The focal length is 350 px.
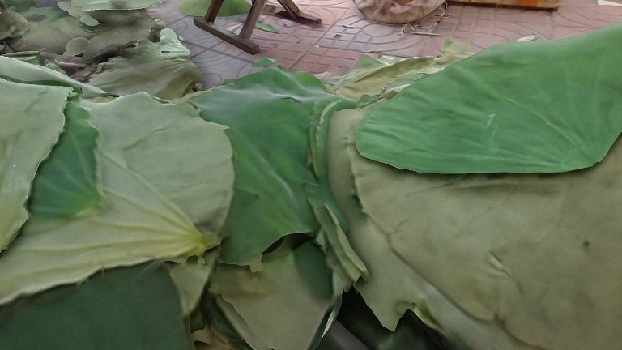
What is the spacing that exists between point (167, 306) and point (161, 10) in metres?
1.38

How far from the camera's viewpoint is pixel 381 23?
44.39 inches

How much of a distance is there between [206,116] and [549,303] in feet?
1.54

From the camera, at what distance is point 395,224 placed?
1.355 ft

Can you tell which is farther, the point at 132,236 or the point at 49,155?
the point at 49,155

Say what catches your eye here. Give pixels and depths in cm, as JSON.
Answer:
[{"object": "pale leaf", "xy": [144, 152], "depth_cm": 42.6}, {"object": "dark green leaf", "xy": [256, 118], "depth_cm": 51.4}]

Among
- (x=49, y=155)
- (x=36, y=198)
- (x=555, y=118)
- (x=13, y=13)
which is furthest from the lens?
(x=13, y=13)

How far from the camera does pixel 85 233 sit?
322mm

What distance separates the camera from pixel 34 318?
264mm

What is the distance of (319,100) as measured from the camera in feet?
1.99

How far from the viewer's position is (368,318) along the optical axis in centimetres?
42.2

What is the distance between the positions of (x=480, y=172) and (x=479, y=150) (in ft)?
0.10

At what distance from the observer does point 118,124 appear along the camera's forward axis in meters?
0.45

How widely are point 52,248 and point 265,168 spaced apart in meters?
0.22

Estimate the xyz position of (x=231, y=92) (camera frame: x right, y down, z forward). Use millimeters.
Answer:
(-135, -139, 600)

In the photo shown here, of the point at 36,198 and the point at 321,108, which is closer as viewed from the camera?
the point at 36,198

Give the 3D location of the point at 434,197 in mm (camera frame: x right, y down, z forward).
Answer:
(153, 27, 438)

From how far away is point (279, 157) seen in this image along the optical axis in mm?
470
